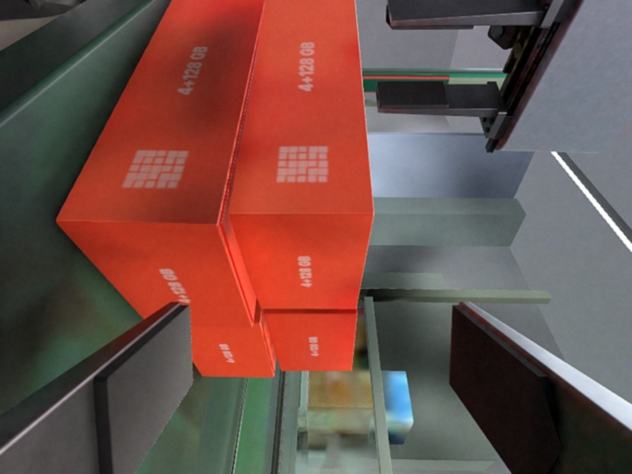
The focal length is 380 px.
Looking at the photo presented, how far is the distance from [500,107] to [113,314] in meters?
0.29

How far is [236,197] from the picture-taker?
142mm

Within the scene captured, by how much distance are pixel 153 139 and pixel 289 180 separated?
2.21 inches

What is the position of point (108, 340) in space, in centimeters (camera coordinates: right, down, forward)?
(-8.7, 4.3, 15.9)

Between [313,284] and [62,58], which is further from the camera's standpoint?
[313,284]

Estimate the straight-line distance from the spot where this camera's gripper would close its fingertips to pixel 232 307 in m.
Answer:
0.06

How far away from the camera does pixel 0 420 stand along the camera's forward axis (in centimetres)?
6.2

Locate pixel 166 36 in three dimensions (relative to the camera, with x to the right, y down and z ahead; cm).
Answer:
(-7.7, -10.3, 19.4)

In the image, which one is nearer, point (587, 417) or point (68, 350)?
point (587, 417)

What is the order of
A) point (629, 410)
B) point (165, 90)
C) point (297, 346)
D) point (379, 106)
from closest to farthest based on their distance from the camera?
point (629, 410)
point (165, 90)
point (297, 346)
point (379, 106)

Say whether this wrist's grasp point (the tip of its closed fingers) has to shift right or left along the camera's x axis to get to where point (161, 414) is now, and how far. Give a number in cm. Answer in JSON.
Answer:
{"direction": "left", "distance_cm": 4.4}

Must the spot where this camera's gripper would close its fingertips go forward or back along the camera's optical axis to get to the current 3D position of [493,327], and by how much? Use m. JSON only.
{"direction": "back", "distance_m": 0.026}

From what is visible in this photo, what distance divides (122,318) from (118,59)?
0.11 metres

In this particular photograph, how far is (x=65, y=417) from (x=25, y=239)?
69mm

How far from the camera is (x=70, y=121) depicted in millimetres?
134

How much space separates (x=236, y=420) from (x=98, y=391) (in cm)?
37.5

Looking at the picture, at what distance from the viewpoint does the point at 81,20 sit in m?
0.17

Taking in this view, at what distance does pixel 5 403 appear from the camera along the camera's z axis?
10.7cm

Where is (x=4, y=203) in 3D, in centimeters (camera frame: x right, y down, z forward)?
(-8.8, -0.9, 10.6)

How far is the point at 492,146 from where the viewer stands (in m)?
0.32

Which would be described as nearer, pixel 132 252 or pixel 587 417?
pixel 587 417

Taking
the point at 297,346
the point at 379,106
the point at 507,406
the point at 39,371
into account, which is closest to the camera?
the point at 507,406

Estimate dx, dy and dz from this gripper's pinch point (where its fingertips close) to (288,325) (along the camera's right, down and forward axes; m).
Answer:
(-0.018, 0.017, 0.099)

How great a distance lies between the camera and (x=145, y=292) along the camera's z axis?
166 millimetres

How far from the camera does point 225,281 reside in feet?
0.51

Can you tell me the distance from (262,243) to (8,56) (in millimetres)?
112

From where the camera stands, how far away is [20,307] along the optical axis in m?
0.11
